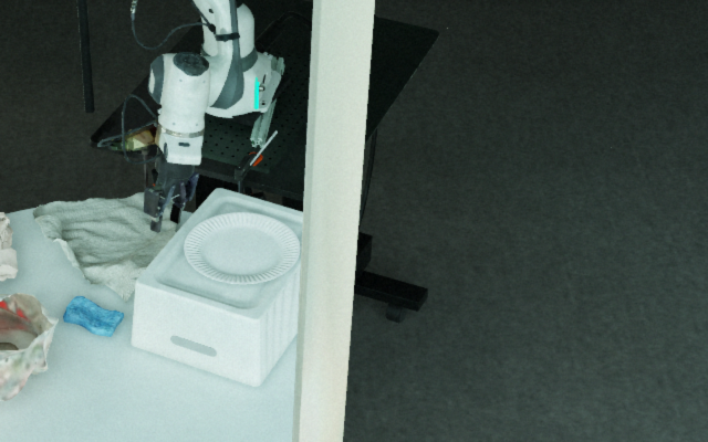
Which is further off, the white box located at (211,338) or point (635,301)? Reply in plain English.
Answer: Point (635,301), I'd say.
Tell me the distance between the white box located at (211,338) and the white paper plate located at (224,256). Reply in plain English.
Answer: Just about 0.6 feet.
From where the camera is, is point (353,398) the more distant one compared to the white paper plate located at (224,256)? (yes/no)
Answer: Yes.
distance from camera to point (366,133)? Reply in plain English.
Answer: It's 12.5 feet away.
